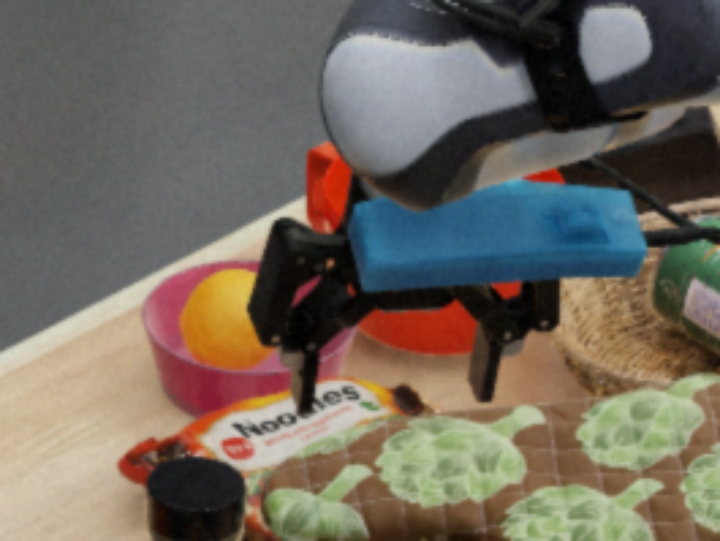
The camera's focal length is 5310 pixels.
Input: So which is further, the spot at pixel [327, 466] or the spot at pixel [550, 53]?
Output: The spot at pixel [327, 466].
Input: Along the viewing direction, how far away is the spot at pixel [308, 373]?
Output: 8.5 feet.
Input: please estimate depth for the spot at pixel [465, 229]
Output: 8.0 feet.
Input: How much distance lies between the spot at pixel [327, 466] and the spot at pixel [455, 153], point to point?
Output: 1.5 feet.
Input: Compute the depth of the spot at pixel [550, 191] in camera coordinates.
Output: 8.1 feet.
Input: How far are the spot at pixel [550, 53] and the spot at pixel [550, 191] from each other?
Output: 0.8 feet.
